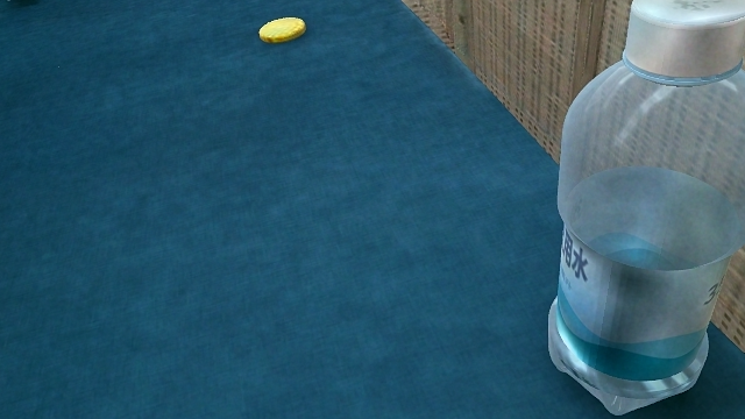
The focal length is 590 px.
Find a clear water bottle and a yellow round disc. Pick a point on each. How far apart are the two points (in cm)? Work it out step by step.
Clear water bottle: at (622, 321), depth ~ 20.5 cm
Yellow round disc: at (274, 30), depth ~ 60.2 cm
Offset in the image plane ~ 29.1 cm
Depth offset = 60.2 - 20.5 = 39.7 cm
Total distance = sqrt(offset in the image plane**2 + depth offset**2) = sqrt(29.1**2 + 39.7**2) = 49.2 cm
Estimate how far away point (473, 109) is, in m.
0.445
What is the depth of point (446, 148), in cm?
41.1
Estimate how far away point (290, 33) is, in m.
0.592
